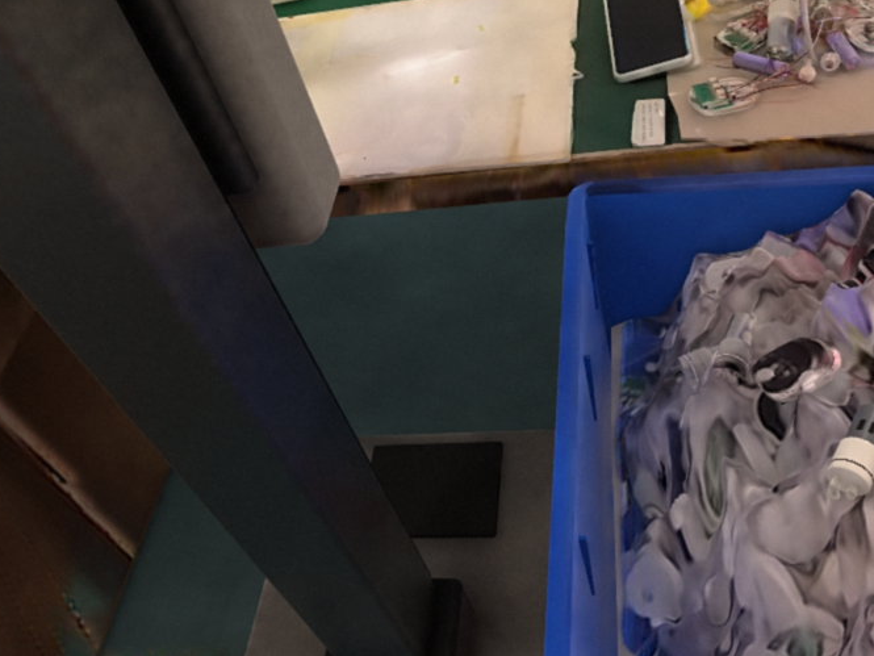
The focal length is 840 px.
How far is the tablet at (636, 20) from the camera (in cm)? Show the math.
Physical size ≈ 7.6 cm
Endpoints: (607, 27), (681, 11)
Size in pixels = √((681 - 607)² + (27 - 11)²) = 76 px
Distance from the camera = focal length × physical size / size in pixels = 840 × 7.6 / 76 = 84.0 cm
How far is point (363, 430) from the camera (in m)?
1.567
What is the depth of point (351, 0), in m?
1.149
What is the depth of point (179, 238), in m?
0.517
